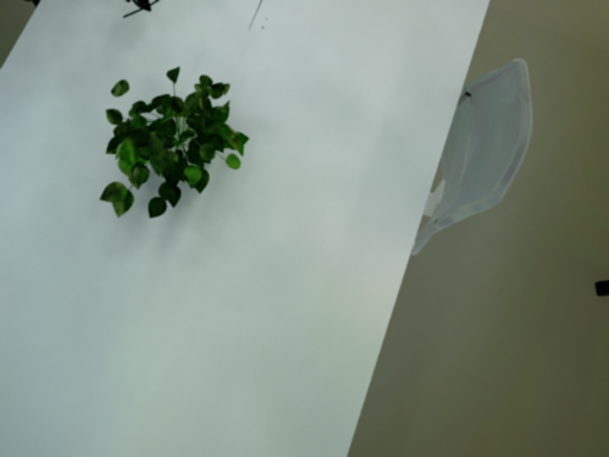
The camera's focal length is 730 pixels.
Which is closer to the camera if you compare the spot at x=25, y=157 and the green potted plant at x=159, y=143?
green potted plant at x=159, y=143

The spot at x=82, y=273 — depth (cm)? Just the number.
178

Determine whether the spot at x=421, y=1 or the spot at x=108, y=158 is closer to the camera.
spot at x=108, y=158

The green potted plant at x=159, y=143 from the spot at x=215, y=416, distance (cm)? Just the number.
64

Is the camera closer to the spot at x=215, y=416 than to the spot at x=422, y=115? Answer yes or no.
yes

What depth would a depth sensor at the camera report for the spot at x=202, y=244 (cm)? Just the number.
184

How far would I have to move to get from the spot at x=202, y=244 to the spot at x=421, y=1 in a straight line (cm)? Just the number.
100

